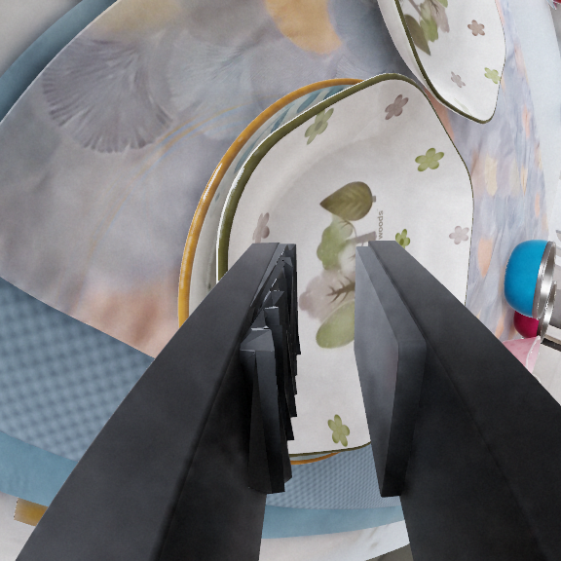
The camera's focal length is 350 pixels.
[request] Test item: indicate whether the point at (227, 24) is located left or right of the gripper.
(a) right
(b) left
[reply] (b) left
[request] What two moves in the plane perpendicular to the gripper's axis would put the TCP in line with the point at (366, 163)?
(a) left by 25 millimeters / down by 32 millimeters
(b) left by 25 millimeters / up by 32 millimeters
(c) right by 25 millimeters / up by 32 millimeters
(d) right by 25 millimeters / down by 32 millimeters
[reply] (c) right by 25 millimeters / up by 32 millimeters
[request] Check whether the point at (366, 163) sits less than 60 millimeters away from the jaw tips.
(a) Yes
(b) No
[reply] (b) No
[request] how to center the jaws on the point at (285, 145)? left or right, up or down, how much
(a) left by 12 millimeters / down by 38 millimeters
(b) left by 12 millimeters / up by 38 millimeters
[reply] (b) left by 12 millimeters / up by 38 millimeters
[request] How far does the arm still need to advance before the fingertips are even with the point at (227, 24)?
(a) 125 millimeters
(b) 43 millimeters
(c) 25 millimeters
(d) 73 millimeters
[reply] (d) 73 millimeters
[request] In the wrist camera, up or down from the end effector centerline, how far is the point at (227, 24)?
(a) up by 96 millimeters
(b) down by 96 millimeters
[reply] (a) up by 96 millimeters
